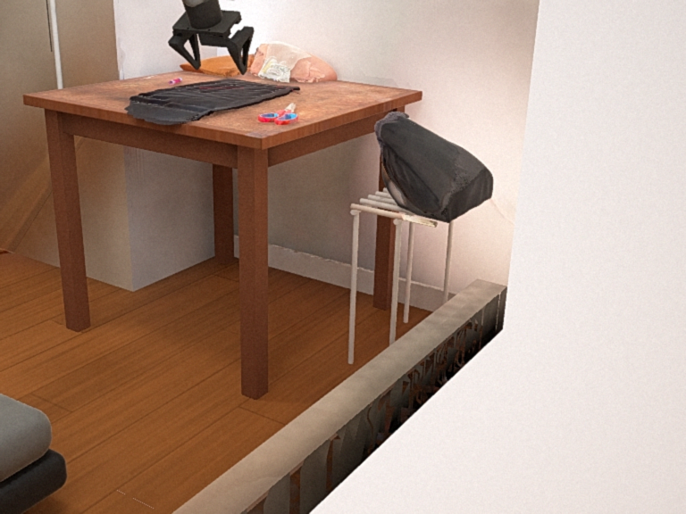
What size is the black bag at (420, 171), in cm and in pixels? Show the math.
Physical span: about 24.5 cm
Opposite edges: (379, 146), (478, 206)
Apparent span = sqrt((478 - 379)^2 + (206 - 146)^2) = 116 px
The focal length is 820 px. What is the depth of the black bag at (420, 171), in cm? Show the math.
Depth = focal length * physical span / apparent span = 820 * 24.5 / 116 = 173.2 cm
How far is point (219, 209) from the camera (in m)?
2.383
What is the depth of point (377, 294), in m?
2.167
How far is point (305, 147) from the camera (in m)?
1.695
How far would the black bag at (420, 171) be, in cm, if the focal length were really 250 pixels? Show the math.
Depth = focal length * physical span / apparent span = 250 * 24.5 / 116 = 52.8 cm
